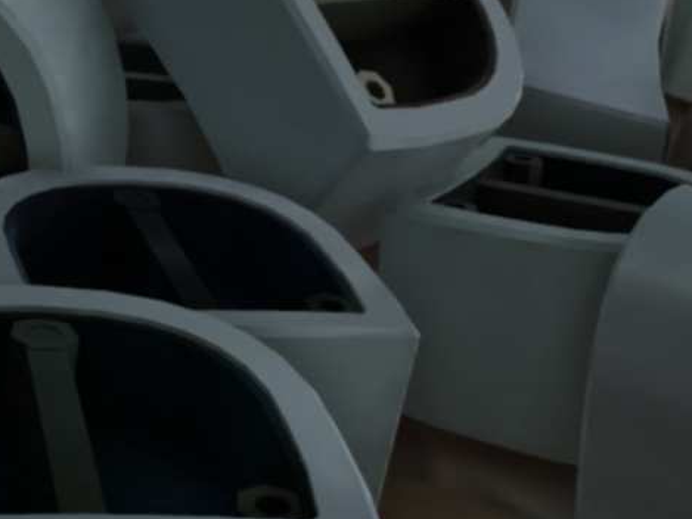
Q1. Say the depth of the spot at pixel (6,80). Answer in a sentence.
A1. The scene depth at the spot at pixel (6,80) is 19.9 cm.

Q2. Distance of the spot at pixel (37,155) from the lens? Answer in a sentence.
A2. The spot at pixel (37,155) is at a depth of 20.1 cm.

Q3. From where the camera sits, does the spot at pixel (505,308) lie nearer than the spot at pixel (663,55)?
A3. Yes.

Q4. Measure how far the spot at pixel (6,80) and the spot at pixel (505,308) are from each other. Answer in a sentence.
A4. The direct distance between the spot at pixel (6,80) and the spot at pixel (505,308) works out to 6.3 cm.

Q5. Estimate depth: the spot at pixel (168,198). Answer in a sentence.
A5. The distance from the camera to the spot at pixel (168,198) comes out to 20.5 cm.

Q6. Give me the range from the camera to the spot at pixel (633,103). Answer in a sentence.
A6. The distance from the camera to the spot at pixel (633,103) is 26.8 cm.

Q7. Let me check the distance from the spot at pixel (37,155) to the spot at pixel (663,55). Answer in a sentence.
A7. The real-world distance between the spot at pixel (37,155) and the spot at pixel (663,55) is approximately 14.2 cm.

